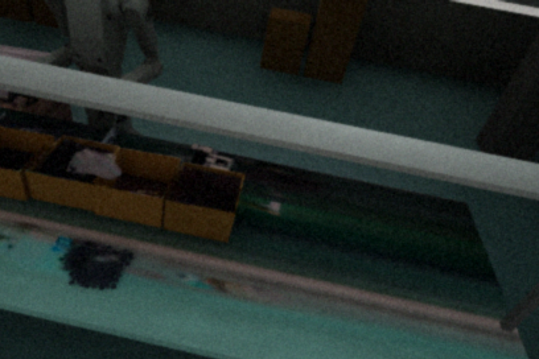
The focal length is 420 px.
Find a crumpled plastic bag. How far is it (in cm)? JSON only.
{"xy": [93, 160], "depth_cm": 181.1}
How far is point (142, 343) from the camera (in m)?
2.24
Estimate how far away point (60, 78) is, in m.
1.76
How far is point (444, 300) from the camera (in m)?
1.80
